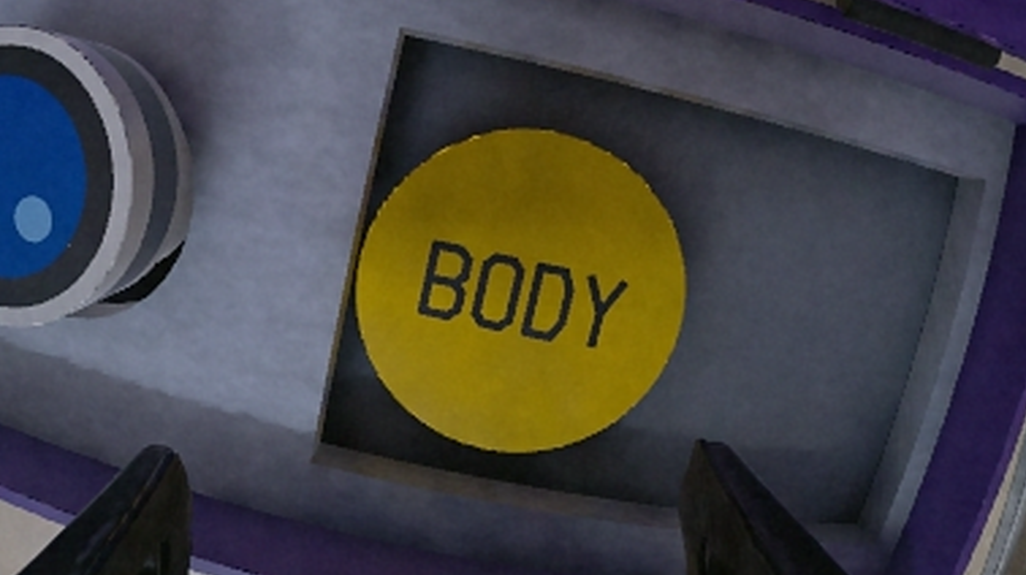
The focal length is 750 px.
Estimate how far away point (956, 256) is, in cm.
15.1
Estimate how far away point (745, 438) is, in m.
0.160
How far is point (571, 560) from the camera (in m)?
0.150
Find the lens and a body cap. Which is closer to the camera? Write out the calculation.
Lens: at (82, 139), depth ≈ 11.6 cm
Body cap: at (549, 231), depth ≈ 14.1 cm
Comparison: 11.6 < 14.1
Closer to the camera: lens
